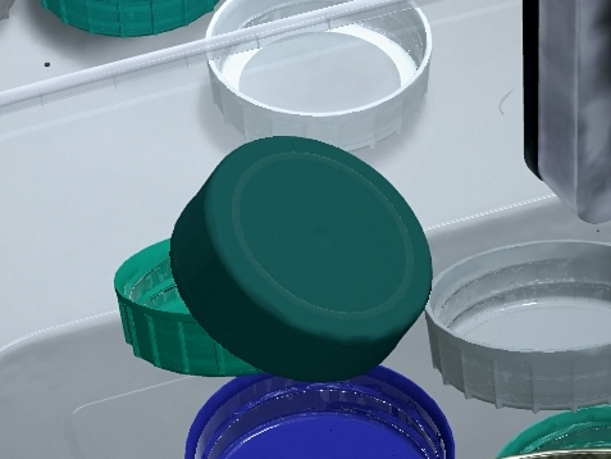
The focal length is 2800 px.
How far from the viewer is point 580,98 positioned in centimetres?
18.9

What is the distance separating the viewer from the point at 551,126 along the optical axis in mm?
194

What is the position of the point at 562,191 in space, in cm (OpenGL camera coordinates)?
(1.8, 0.3, -19.7)

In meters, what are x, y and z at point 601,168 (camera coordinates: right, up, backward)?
(0.021, 0.004, -0.195)

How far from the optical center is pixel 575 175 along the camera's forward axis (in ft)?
0.637

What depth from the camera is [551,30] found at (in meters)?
0.188

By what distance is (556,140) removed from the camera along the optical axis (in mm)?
195

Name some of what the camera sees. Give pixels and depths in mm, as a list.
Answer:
- green cap (324, 287): 425 mm

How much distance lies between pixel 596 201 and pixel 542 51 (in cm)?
1.3

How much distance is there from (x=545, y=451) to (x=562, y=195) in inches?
4.12

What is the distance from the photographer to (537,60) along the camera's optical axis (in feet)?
0.630

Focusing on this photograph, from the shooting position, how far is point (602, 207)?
0.198m

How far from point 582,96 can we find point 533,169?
1.2cm

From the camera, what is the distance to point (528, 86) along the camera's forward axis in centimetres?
19.4
